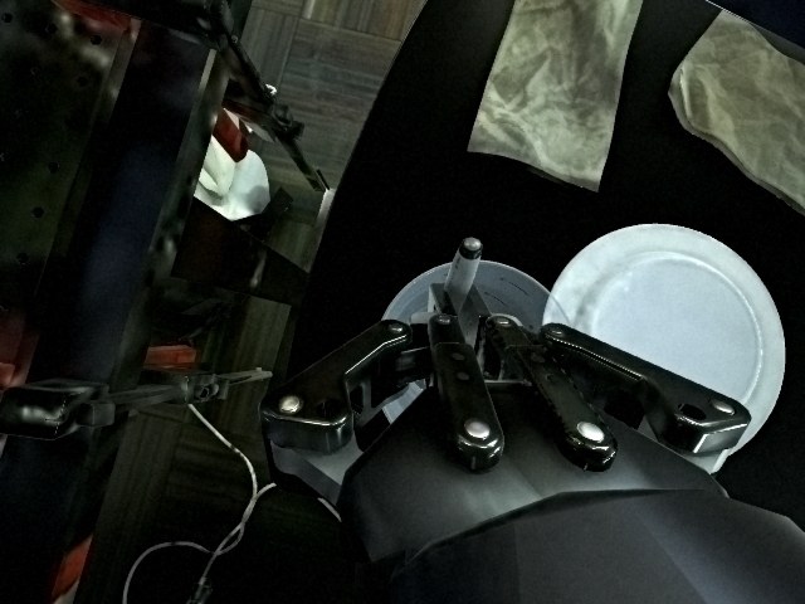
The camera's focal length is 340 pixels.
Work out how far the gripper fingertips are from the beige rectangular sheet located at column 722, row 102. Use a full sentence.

From the fingertips, the distance to the beige rectangular sheet located at column 722, row 102 comes to 0.309 meters.

